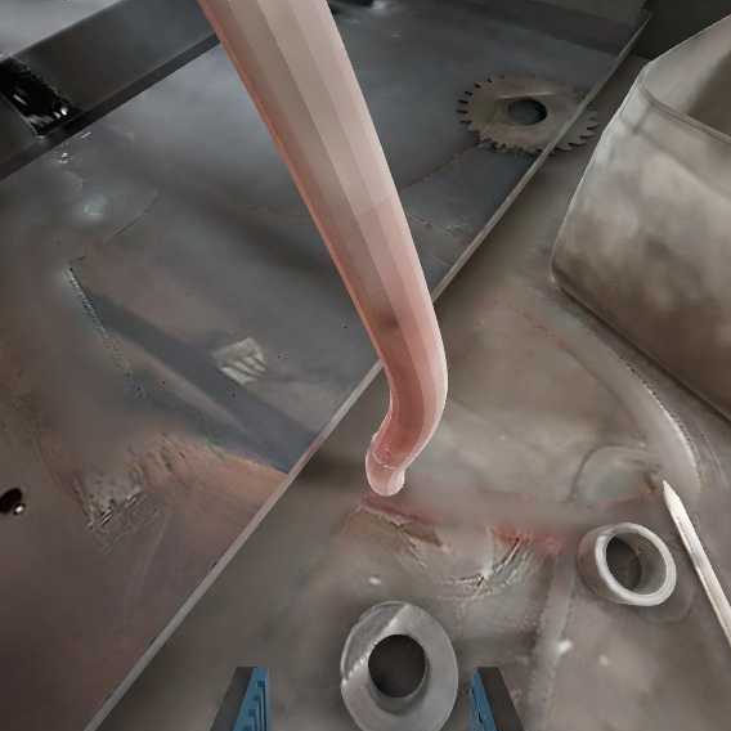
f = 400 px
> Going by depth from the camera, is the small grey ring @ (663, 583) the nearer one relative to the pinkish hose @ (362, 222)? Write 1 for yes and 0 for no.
0
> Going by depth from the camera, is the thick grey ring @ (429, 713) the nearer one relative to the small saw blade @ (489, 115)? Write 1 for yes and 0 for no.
1
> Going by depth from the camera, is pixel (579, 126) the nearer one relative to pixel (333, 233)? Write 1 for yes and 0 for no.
0
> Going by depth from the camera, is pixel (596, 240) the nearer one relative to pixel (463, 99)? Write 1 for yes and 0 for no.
1
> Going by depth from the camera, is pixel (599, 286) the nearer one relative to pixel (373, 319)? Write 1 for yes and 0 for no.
0
